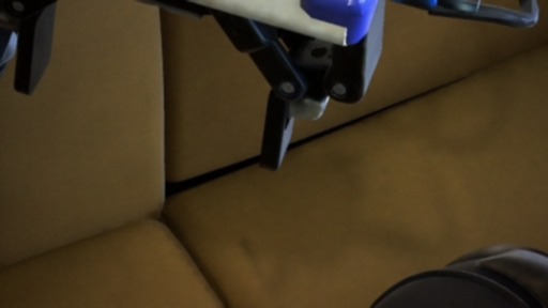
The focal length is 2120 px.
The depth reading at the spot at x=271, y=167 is 75.7 cm.
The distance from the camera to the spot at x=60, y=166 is 118.0 cm.
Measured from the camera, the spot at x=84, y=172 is 119.6 cm away.
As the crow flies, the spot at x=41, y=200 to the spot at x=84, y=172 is 2.9 cm.
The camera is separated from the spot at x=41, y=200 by 119.4 cm.
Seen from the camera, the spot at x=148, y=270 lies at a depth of 121.0 cm.
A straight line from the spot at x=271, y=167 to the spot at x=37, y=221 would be 47.1 cm long.
